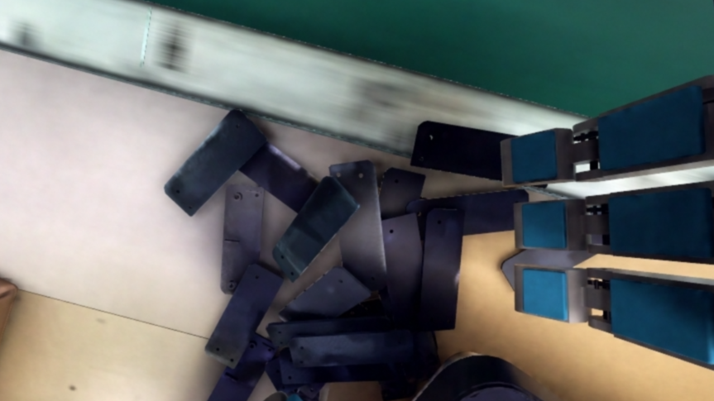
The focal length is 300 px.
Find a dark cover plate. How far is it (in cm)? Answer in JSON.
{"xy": [475, 154], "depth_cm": 18.5}
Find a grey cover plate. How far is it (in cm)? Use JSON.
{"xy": [337, 297], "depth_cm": 19.4}
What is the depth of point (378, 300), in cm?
22.5
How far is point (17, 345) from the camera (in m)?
0.253
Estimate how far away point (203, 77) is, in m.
0.191
